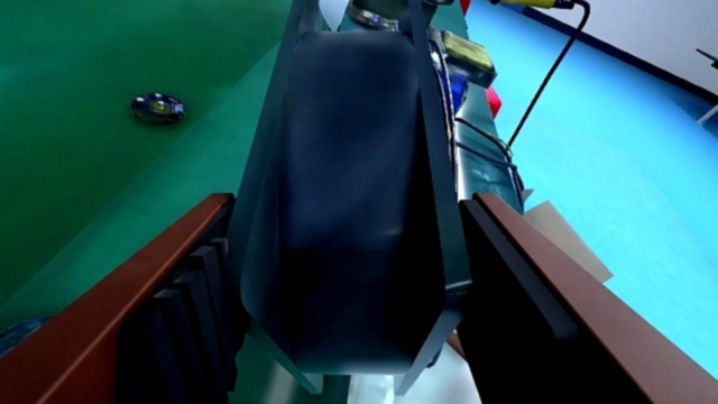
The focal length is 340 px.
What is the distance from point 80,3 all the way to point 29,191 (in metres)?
0.27

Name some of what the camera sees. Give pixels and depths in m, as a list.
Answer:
- yellow sponge (479, 58): 0.350 m
- small round disc (160, 110): 0.287 m

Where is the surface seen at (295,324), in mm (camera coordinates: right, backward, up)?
(-15, -81, -29)

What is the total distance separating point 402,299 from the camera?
7.7 centimetres

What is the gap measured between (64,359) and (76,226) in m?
0.22

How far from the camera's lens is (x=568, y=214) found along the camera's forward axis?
5.651 ft

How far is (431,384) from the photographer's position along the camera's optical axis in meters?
0.21

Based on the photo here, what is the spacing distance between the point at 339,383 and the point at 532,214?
97.3 centimetres

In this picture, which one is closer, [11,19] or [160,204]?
[160,204]

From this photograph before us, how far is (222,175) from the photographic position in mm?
267

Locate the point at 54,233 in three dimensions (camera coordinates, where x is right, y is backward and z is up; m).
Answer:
(-0.176, -0.196, -0.018)

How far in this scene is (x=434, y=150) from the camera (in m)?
0.07

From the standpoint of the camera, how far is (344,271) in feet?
0.25

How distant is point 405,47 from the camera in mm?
88

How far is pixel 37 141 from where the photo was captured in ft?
0.76

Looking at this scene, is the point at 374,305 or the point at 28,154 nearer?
the point at 374,305

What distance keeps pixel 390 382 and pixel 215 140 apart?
23.1 cm

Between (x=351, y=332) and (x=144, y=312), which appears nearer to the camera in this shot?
(x=144, y=312)
